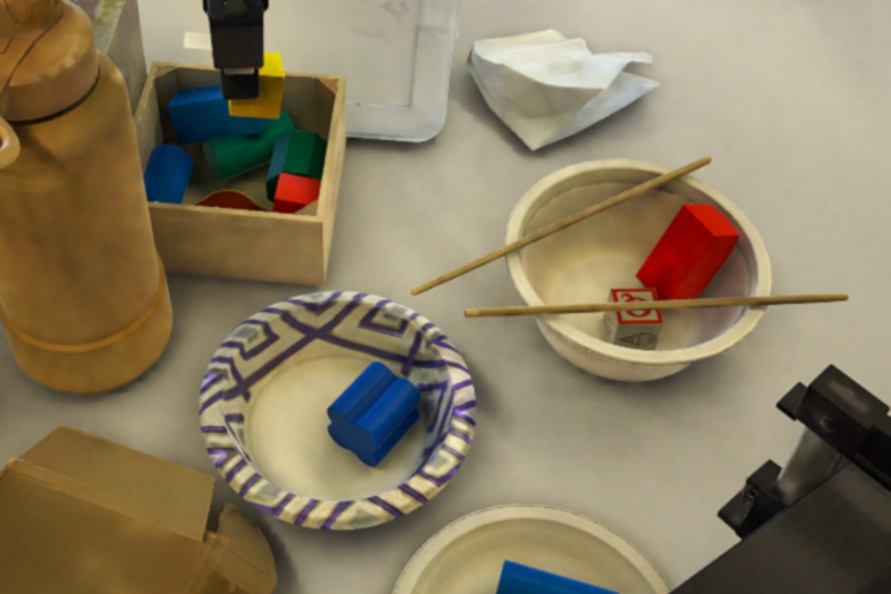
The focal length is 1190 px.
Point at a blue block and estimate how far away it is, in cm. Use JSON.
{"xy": [378, 395], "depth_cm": 65.6}
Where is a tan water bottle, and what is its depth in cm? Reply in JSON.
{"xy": [70, 282], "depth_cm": 61.9}
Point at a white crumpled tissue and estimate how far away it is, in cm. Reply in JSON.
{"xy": [531, 100], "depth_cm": 83.5}
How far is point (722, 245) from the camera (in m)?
0.70
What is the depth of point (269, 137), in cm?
80.0
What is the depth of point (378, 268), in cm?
76.4
